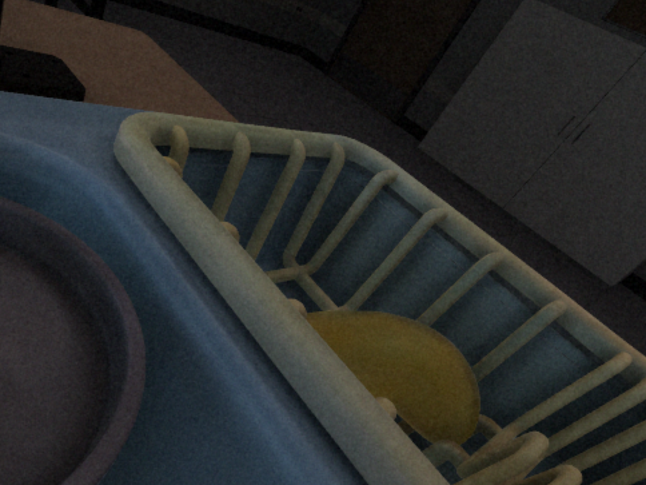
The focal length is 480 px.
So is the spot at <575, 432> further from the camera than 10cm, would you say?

yes

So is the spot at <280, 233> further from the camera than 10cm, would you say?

yes

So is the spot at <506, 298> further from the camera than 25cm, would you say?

no

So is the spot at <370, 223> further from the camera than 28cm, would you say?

no

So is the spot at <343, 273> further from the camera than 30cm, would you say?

no

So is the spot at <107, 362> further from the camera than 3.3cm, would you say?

yes

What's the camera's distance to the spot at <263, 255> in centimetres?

around 22.0cm

